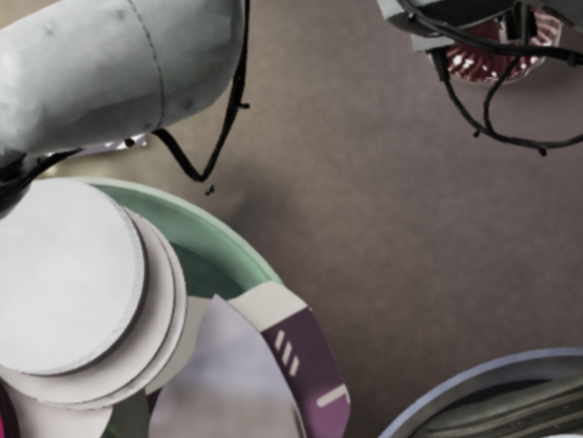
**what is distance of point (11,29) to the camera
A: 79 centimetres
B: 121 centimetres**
B

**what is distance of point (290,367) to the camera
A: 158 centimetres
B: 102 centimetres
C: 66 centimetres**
A

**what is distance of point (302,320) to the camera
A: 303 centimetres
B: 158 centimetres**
B

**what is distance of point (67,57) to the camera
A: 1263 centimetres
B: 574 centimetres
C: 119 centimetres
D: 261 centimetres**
C

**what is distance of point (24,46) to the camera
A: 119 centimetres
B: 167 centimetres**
A

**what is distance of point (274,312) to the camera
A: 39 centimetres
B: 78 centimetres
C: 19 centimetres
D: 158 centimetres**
D

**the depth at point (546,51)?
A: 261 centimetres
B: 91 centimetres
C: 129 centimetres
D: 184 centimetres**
C

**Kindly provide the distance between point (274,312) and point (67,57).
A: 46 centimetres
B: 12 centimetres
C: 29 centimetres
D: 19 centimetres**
A

